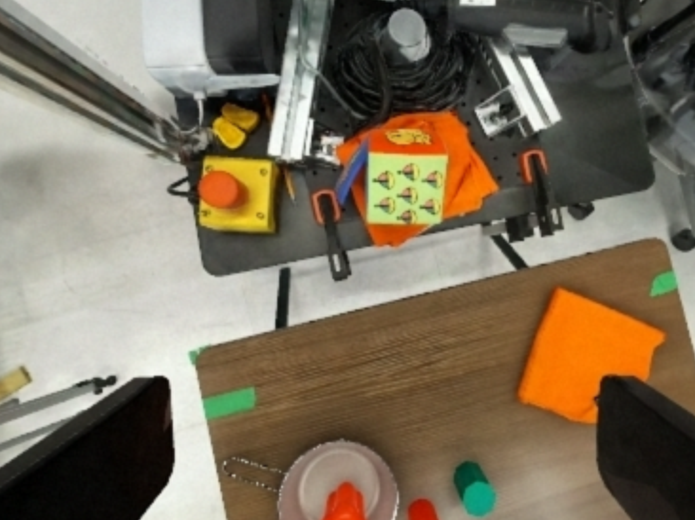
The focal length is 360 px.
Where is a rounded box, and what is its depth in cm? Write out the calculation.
Pixel: (185, 27)
Edges: (142, 37), (273, 29)
Size in pixels = √((273 − 142)² + (37 − 29)²) = 131 px
Physical size ≈ 13.5 cm
Depth = focal length × physical size / size in pixels = 360 × 13.5 / 131 = 37.1 cm
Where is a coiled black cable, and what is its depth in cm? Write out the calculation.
Pixel: (388, 95)
Edges: (356, 24), (432, 113)
Size in pixels = √((432 − 356)² + (113 − 24)²) = 117 px
Physical size ≈ 13.9 cm
Depth = focal length × physical size / size in pixels = 360 × 13.9 / 117 = 42.8 cm
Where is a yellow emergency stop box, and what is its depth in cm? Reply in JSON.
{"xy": [234, 200], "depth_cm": 34.4}
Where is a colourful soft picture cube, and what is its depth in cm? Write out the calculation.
Pixel: (395, 200)
Edges: (340, 176), (446, 176)
Size in pixels = 446 − 340 = 106 px
Physical size ≈ 11.2 cm
Depth = focal length × physical size / size in pixels = 360 × 11.2 / 106 = 38.0 cm
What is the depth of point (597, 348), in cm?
45.3
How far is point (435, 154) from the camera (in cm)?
33.8
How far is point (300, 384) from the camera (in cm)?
43.8
